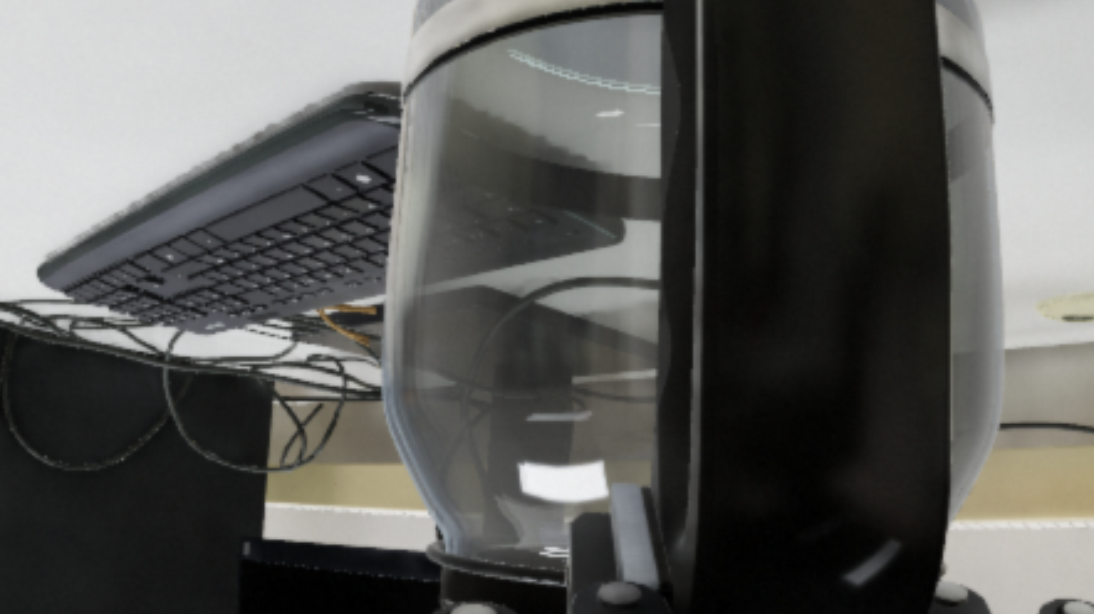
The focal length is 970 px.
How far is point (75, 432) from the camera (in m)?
0.925
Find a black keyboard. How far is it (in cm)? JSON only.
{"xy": [325, 229], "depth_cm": 47.9}
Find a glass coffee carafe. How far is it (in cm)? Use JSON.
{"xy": [723, 30], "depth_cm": 11.1}
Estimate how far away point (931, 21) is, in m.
0.112
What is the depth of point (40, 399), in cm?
89.6
